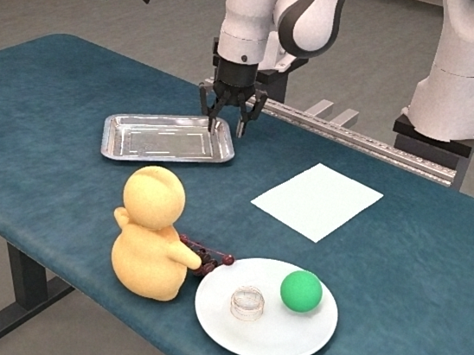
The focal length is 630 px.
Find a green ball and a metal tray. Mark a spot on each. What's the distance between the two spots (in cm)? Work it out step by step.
Green ball: at (299, 298), depth ≈ 87.3 cm
Metal tray: at (168, 133), depth ≈ 131.2 cm
Gap in the image plane ≈ 34.7 cm
Depth gap = 131.2 − 87.3 = 43.9 cm
Straight-line distance = √(gap in the image plane² + depth gap²) = √(34.7² + 43.9²) = 56.0 cm
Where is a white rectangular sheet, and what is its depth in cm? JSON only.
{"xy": [342, 193], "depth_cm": 117.2}
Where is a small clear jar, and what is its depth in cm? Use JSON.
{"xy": [253, 315], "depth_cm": 88.2}
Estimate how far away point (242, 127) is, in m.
1.256
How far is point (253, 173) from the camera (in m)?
1.213
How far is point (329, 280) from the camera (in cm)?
97.5
